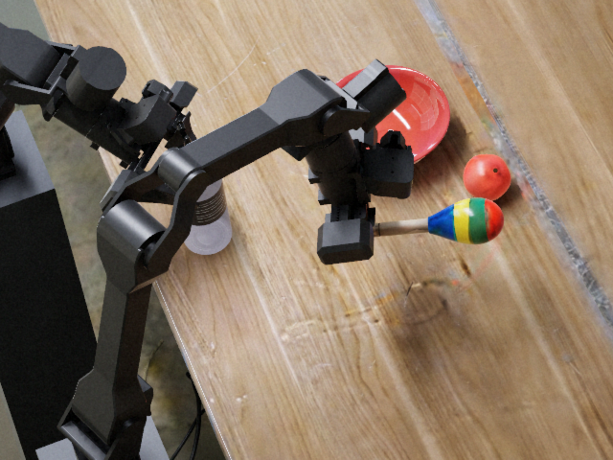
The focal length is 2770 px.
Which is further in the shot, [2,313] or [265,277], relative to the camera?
[2,313]

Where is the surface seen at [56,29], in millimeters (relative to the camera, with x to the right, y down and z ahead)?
(-327, -263, 3630)

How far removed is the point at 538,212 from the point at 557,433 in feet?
1.050

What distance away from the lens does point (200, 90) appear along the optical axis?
3.544 meters

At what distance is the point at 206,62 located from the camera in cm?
357.1

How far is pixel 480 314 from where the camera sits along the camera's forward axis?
329.5 centimetres

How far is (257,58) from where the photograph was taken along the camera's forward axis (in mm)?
3567

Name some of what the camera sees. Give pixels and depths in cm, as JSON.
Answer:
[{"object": "multicoloured maraca", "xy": [469, 228], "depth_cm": 318.5}, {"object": "red ball shaped fruit", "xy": [481, 172], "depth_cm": 335.5}]

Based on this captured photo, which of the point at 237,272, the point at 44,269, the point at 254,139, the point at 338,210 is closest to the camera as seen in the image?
the point at 254,139

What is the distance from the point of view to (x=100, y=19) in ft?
11.918

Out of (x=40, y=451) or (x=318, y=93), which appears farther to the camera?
(x=40, y=451)

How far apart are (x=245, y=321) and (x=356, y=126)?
0.370 metres

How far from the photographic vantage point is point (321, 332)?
3.302m

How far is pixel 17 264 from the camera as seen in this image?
355.9 cm

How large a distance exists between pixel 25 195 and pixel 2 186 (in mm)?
35

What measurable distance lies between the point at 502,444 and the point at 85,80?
63.7 cm

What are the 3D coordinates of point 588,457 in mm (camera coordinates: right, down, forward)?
(323, 260, 3163)

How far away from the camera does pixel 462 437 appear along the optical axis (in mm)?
3195
